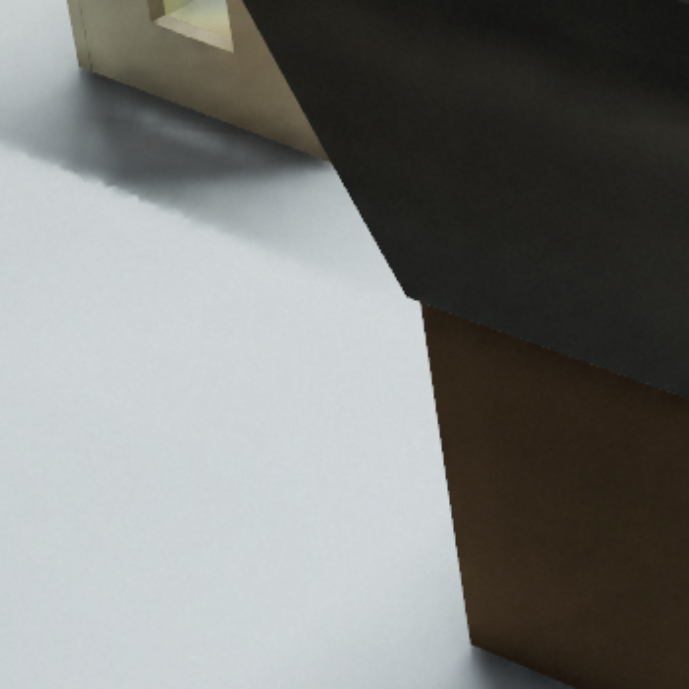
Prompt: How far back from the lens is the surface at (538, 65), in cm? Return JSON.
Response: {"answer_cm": 89}

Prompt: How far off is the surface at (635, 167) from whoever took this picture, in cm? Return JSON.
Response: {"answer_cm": 90}

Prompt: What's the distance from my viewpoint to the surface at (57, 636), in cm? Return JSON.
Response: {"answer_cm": 115}

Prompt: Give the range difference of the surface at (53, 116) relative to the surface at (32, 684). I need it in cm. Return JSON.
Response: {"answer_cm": 30}

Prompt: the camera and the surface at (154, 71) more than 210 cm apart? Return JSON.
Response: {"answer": false}

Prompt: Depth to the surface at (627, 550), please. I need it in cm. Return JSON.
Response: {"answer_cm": 105}

